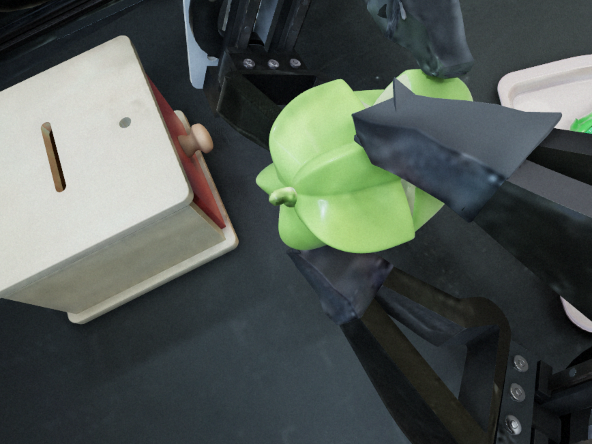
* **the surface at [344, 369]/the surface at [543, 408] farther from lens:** surface at [344, 369]
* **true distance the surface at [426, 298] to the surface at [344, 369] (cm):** 19.2
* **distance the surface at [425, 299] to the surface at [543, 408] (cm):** 5.0
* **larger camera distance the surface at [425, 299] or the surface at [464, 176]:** surface at [425, 299]
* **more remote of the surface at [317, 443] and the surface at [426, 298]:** surface at [317, 443]
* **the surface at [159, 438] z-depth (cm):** 31.8
